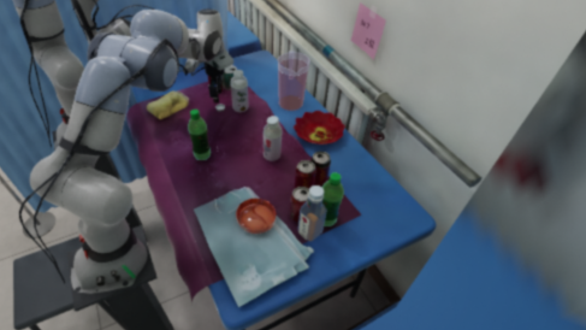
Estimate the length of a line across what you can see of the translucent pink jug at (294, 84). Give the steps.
Actual span ≈ 23.0 cm
Opposite edges: (294, 52), (294, 110)
Span in the image = 110 − 52 = 58 px
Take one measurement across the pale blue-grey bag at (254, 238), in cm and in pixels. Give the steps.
Actual span ≈ 24.1 cm
Opposite edges: (215, 258), (284, 224)
Span in the image = √((284 − 215)² + (258 − 224)²) = 77 px
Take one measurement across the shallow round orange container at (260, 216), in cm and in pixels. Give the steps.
Actual span ≈ 12.3 cm
Opposite edges: (236, 216), (275, 216)
Span in the image = 275 − 236 = 39 px
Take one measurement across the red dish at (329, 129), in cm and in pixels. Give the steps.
Actual span ≈ 18.5 cm
Opposite edges: (295, 124), (342, 131)
Span in the image = √((342 − 295)² + (131 − 124)²) = 48 px
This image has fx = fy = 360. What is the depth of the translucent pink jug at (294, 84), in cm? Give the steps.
Distance = focal length × actual span / span in the image = 360 × 23.0 / 58 = 142.8 cm
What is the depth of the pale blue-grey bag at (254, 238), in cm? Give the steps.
Distance = focal length × actual span / span in the image = 360 × 24.1 / 77 = 112.7 cm
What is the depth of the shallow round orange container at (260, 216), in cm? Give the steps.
Distance = focal length × actual span / span in the image = 360 × 12.3 / 39 = 113.5 cm
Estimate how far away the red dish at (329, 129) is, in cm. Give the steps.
Distance = focal length × actual span / span in the image = 360 × 18.5 / 48 = 138.8 cm
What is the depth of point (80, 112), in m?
0.760
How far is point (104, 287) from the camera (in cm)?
101.9
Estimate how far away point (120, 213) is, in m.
0.785
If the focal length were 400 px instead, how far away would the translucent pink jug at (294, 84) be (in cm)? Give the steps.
Distance = focal length × actual span / span in the image = 400 × 23.0 / 58 = 158.6 cm
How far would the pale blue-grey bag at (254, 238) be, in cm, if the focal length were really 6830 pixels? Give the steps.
Distance = focal length × actual span / span in the image = 6830 × 24.1 / 77 = 2137.7 cm
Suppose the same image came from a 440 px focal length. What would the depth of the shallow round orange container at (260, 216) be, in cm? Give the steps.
Distance = focal length × actual span / span in the image = 440 × 12.3 / 39 = 138.8 cm
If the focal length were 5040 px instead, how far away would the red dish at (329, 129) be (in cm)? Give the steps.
Distance = focal length × actual span / span in the image = 5040 × 18.5 / 48 = 1942.5 cm
